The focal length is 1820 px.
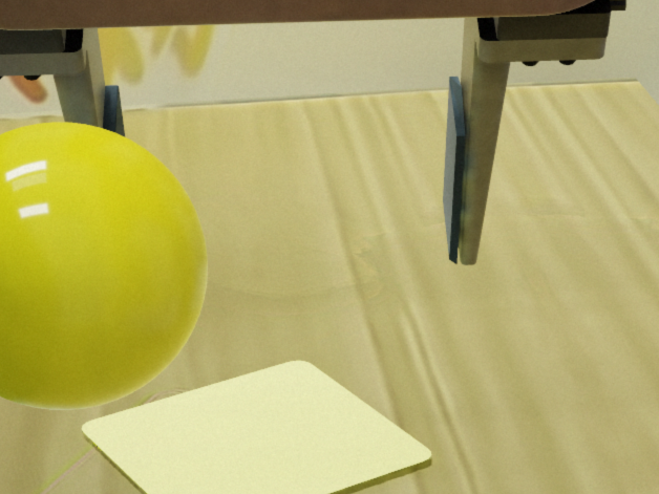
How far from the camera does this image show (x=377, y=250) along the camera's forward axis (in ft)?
2.13

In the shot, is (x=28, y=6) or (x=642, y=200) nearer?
(x=28, y=6)

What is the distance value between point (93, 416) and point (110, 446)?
0.89 inches

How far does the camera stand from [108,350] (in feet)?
0.59

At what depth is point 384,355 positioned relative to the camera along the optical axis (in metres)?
0.57

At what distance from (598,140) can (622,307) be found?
16.4cm

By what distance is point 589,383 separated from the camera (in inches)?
21.74

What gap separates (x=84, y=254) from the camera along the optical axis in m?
0.18

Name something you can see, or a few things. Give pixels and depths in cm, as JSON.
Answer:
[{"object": "yellow card", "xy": [191, 436], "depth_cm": 52.4}]

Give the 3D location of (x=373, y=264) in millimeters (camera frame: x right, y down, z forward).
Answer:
(15, 6, 638)

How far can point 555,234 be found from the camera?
66.0 cm

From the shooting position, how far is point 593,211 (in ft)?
2.23

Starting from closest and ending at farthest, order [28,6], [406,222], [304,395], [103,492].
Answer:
1. [28,6]
2. [103,492]
3. [304,395]
4. [406,222]

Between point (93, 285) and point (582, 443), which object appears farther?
point (582, 443)

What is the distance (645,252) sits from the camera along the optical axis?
64.3 cm

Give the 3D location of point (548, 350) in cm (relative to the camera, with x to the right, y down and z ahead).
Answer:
(6.9, 3.3, 57.3)

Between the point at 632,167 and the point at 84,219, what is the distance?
0.56 meters

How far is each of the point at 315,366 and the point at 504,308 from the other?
0.242 ft
